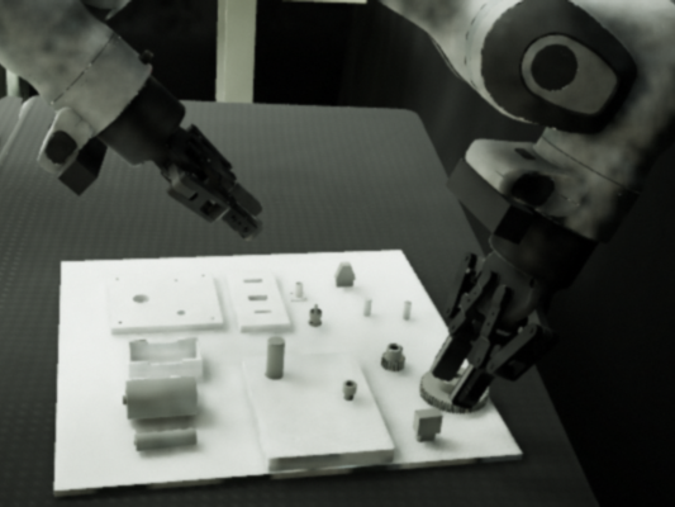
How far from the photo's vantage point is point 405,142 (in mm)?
1562

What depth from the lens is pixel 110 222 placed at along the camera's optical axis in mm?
1246

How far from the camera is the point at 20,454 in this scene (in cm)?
84.7

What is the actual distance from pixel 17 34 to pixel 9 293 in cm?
31.2

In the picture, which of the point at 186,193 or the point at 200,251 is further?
the point at 200,251

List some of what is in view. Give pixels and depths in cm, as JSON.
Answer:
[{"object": "gray thin rod", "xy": [166, 436], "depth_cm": 85.1}, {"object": "gray thick cylinder", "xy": [152, 399], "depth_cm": 87.5}, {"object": "gray peg", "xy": [274, 350], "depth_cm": 92.2}]

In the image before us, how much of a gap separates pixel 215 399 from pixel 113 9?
36.6cm

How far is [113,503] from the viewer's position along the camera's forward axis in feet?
2.633

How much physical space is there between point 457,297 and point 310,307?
23.3 centimetres

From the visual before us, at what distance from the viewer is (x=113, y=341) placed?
0.998 meters

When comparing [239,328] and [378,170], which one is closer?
[239,328]

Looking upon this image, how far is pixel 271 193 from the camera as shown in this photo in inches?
53.45

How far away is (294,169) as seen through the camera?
1437 millimetres

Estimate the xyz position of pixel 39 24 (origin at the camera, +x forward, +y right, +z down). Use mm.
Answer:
(874, -250, -192)

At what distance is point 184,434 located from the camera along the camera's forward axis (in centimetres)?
85.5

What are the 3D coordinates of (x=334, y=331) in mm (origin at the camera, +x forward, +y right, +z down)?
(1044, -3, 78)

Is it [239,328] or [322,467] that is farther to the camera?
[239,328]

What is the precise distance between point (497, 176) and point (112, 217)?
0.627 m
